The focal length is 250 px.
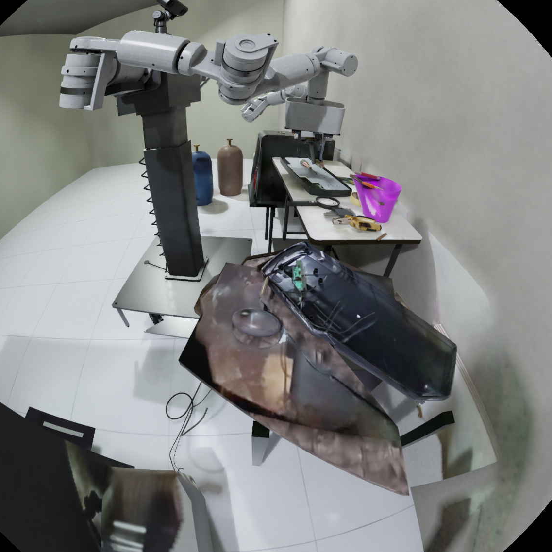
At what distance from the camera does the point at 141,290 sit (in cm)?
100.5

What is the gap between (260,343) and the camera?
48.6cm

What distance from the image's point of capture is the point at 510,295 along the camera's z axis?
0.421 m

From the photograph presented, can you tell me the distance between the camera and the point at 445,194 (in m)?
0.627

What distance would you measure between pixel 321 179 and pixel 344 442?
0.900m

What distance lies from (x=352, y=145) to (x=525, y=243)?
103.9cm

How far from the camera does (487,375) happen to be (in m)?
0.468

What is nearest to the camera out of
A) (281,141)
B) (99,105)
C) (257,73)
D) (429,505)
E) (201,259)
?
(257,73)

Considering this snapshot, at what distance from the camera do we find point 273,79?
0.390 metres

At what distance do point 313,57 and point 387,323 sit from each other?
60.2 centimetres

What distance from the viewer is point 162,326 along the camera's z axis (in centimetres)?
105.6

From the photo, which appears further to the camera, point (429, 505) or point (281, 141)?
point (281, 141)

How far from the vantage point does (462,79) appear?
41.8 cm

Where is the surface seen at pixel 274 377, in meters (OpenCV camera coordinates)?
(-0.002, 0.185, 0.432)

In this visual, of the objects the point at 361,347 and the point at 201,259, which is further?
the point at 201,259

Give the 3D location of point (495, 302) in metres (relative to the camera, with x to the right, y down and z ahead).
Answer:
(0.564, 0.064, 0.469)

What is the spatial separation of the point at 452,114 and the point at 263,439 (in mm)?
953
